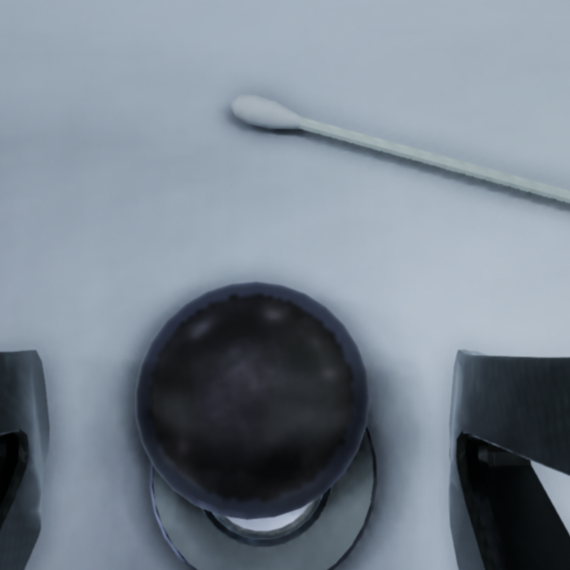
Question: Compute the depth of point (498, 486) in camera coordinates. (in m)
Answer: 0.068 m

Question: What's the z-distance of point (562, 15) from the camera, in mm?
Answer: 112 mm

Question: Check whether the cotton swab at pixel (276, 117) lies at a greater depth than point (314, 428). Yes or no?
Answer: Yes

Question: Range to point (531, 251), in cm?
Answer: 10.2 cm

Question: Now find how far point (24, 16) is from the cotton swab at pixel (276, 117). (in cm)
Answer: 5.1 cm

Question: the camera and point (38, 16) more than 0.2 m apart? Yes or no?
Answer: No

